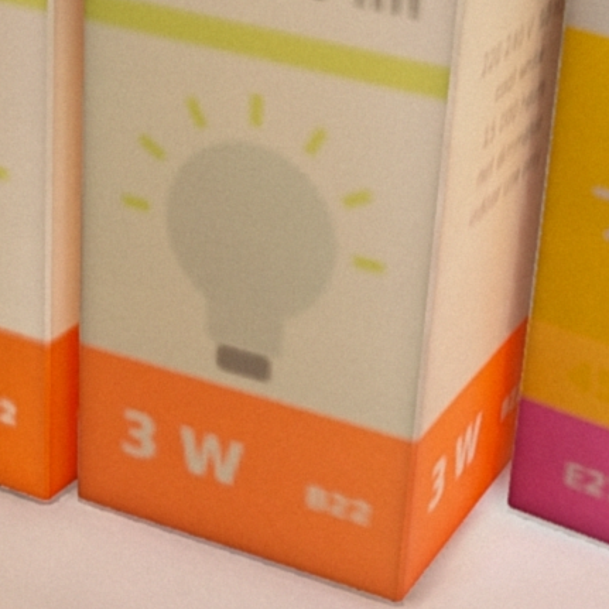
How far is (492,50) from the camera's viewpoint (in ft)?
0.80

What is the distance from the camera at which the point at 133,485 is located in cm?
28.0

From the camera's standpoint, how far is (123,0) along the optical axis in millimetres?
249

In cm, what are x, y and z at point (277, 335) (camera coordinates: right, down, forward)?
(-0.4, 0.4, 25.8)

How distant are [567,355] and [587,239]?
0.02 metres

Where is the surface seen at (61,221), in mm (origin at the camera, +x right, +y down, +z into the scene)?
(-34, -12, 268)

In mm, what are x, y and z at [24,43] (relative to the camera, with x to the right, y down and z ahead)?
(-37, -35, 257)

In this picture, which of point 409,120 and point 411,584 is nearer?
point 409,120

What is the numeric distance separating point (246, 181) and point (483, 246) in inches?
1.35

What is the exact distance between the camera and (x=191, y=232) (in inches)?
10.18

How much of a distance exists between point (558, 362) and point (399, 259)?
4.2 cm

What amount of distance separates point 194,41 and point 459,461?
7.3 centimetres

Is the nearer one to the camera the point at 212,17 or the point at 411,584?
the point at 212,17

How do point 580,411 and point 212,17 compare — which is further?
point 580,411

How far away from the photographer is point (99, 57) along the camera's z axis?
254mm

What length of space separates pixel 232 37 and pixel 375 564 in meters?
0.07

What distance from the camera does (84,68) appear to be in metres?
0.26

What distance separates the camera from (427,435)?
0.848ft

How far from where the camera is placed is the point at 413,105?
23.6 centimetres

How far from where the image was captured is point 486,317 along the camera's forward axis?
0.27 m

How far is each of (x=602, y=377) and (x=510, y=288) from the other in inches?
0.73
